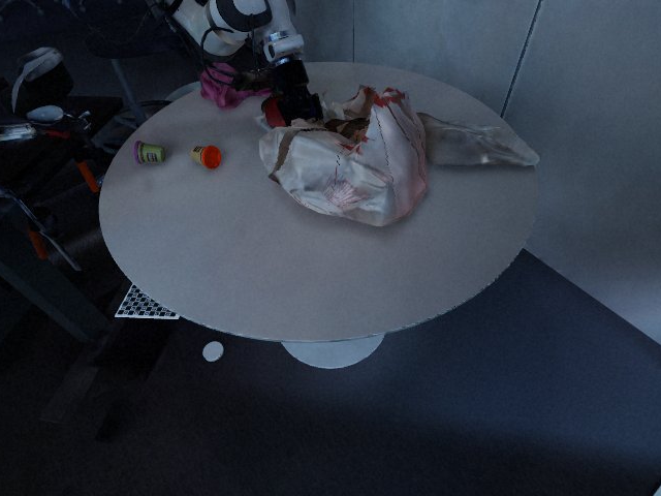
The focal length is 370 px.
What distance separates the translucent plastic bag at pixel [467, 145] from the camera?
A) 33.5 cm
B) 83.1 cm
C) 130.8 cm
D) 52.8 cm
B
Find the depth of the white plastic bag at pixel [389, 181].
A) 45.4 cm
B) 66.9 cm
B
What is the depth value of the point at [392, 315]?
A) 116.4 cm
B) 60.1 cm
B
